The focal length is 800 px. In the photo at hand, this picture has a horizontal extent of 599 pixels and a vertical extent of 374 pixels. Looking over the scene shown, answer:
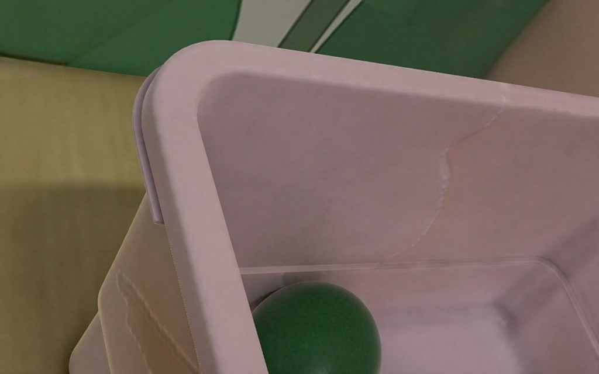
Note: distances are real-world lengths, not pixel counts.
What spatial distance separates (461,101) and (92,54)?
0.187 meters

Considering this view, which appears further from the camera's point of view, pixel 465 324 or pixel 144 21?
pixel 465 324

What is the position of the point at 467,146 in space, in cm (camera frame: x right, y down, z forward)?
(5.8, -1.4, 27.9)

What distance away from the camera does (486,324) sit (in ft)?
1.356

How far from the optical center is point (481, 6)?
1.423ft

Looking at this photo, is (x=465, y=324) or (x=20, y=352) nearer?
(x=20, y=352)

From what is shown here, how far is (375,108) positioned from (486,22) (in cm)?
23.8

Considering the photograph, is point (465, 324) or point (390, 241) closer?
point (390, 241)

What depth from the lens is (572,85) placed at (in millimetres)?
448

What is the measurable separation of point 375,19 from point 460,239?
129 mm

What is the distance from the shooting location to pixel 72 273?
310 millimetres

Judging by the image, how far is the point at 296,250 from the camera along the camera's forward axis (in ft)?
0.981

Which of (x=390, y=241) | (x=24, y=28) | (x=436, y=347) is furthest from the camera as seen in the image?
(x=436, y=347)

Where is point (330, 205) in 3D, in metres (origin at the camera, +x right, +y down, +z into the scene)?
(0.011, 0.007, 0.279)

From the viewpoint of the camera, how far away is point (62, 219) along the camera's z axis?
321mm

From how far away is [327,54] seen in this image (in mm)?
419

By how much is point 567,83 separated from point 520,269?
0.122m

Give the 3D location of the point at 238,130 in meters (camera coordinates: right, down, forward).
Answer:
(-0.017, -0.016, 0.225)

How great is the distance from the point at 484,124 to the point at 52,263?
16.9cm

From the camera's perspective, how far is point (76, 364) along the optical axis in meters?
0.279

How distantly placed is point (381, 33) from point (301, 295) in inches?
7.00

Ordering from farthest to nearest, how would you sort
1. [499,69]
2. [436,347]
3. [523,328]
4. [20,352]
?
[499,69]
[523,328]
[436,347]
[20,352]

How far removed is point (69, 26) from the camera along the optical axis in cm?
34.9
